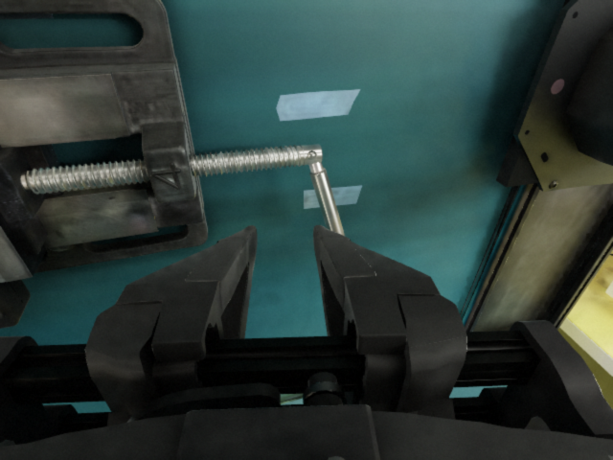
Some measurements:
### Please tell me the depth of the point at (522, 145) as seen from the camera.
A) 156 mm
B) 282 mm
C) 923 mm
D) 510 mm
B

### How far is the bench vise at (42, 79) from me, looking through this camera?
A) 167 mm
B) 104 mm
A

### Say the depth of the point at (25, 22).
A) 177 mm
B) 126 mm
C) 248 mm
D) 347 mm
A

